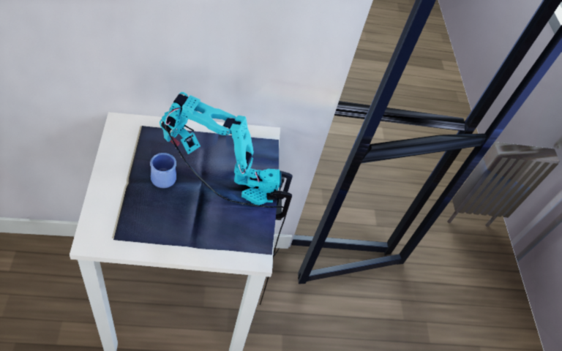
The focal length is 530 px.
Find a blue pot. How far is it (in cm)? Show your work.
Pixel: (160, 167)
Opposite edges: (163, 153), (163, 187)
Apparent size = 187 - 153 = 34 px
Physical size ≈ 9.4 cm
Distance = focal length · physical size / apparent size = 530 · 9.4 / 34 = 146.5 cm
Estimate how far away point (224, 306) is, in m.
2.05
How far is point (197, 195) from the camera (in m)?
1.45
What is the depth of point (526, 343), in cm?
216.8
